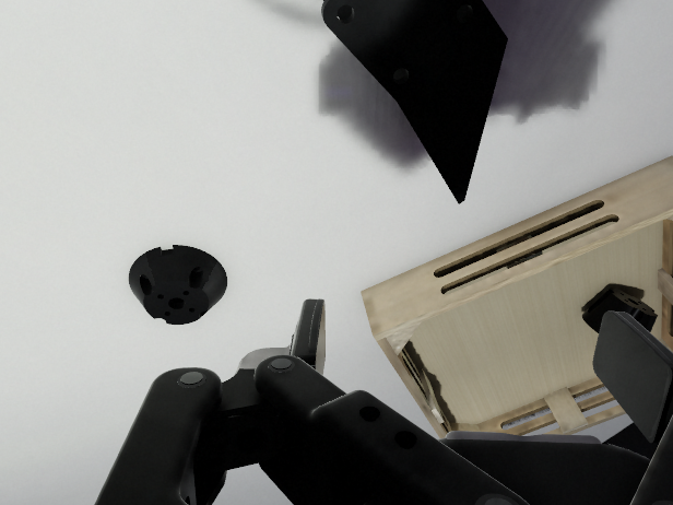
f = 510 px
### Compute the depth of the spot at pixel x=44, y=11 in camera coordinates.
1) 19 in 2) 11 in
2

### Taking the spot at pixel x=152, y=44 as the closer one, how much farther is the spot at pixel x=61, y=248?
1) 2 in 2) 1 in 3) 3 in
3

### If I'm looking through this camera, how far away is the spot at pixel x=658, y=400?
5 in

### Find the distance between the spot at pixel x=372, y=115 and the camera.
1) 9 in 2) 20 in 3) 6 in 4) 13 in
4

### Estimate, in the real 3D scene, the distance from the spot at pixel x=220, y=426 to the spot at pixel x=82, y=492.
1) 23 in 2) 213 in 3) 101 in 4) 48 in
1

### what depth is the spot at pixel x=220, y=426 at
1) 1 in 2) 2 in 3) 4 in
3

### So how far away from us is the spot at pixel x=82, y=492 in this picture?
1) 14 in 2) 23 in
2

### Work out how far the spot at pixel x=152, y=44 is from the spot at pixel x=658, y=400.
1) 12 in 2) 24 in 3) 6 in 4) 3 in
1

